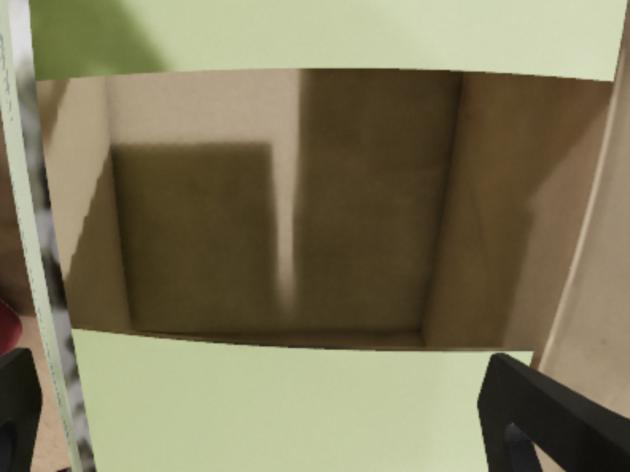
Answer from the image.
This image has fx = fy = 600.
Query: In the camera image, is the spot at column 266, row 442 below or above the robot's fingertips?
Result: The spot at column 266, row 442 appears below the robot's fingertips in the camera image.
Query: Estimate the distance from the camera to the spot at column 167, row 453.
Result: Approximately 0.225 metres.
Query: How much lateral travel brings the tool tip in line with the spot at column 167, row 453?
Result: From here, 0.037 metres left.
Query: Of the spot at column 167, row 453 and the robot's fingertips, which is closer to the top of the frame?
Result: The robot's fingertips are closer to the top edge than the spot at column 167, row 453.
